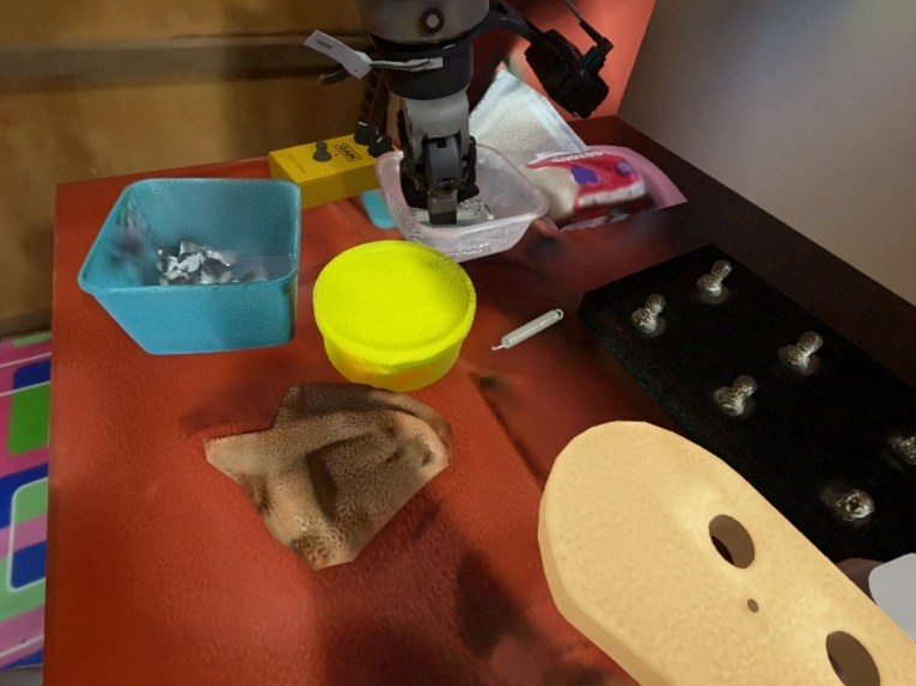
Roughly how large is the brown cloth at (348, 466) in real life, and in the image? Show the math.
Physical span ≈ 8.4 cm
Edge pixels: (280, 398), (395, 513)
Span in pixels = √((395 - 280)² + (513 - 398)²) = 163 px
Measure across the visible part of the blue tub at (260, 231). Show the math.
Physical span ≈ 12.8 cm
Edge pixels: (82, 266), (298, 266)
Span in pixels = 298 - 82 = 216 px
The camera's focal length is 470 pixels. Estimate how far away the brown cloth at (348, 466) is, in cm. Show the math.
Distance from the camera = focal length × physical span / span in pixels = 470 × 8.4 / 163 = 24.2 cm
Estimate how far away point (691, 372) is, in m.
0.284
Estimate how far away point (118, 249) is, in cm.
27.6
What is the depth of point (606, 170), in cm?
40.2
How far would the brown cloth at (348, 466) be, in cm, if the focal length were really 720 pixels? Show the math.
Distance from the camera = focal length × physical span / span in pixels = 720 × 8.4 / 163 = 37.1 cm
